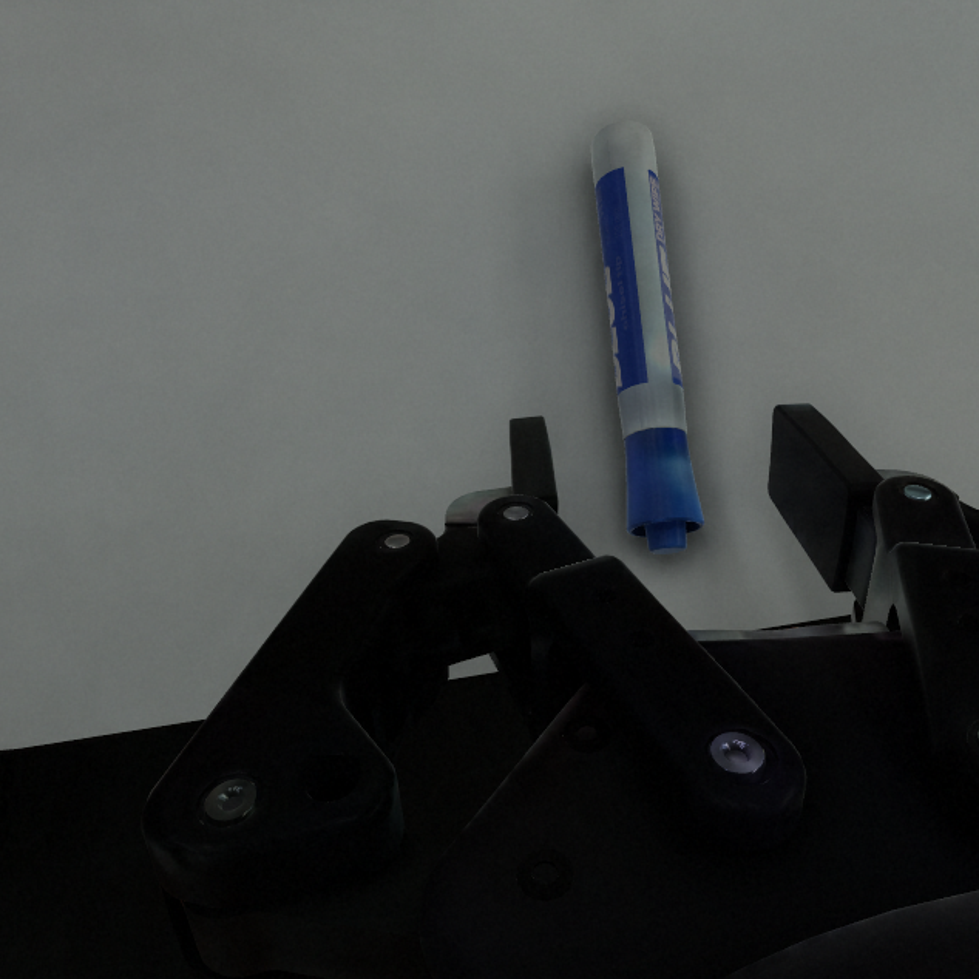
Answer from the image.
open gripper how much for the blue marker at <646, 252> in mm?

About 17 millimeters.

How far does the camera sit from the blue marker at <646, 252> in mm?

About 213 millimeters.

